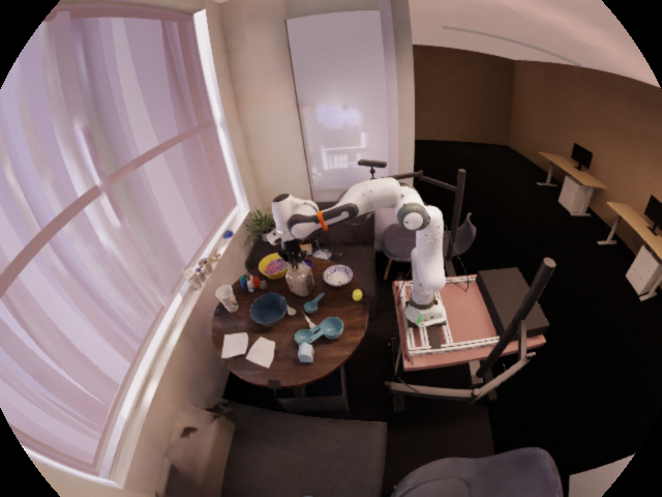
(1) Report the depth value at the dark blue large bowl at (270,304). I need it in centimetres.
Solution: ~117cm
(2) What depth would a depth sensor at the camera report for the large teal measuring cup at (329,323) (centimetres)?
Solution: ~104cm
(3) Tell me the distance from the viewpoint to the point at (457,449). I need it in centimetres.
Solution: ~124cm
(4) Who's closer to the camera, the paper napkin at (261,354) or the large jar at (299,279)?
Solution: The paper napkin
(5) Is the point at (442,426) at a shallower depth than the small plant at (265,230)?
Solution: Yes
